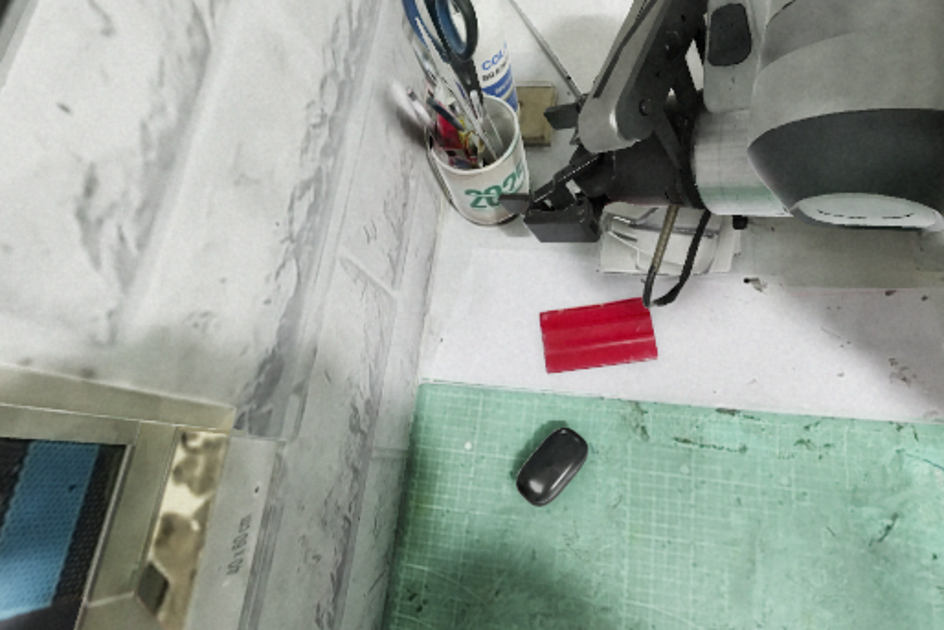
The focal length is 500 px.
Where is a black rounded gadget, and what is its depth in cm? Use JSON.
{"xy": [537, 474], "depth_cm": 41.7}
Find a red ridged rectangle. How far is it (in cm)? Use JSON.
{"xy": [629, 335], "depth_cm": 46.3}
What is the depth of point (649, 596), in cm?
40.4
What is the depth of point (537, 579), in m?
0.422
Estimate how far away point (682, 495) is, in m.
0.420
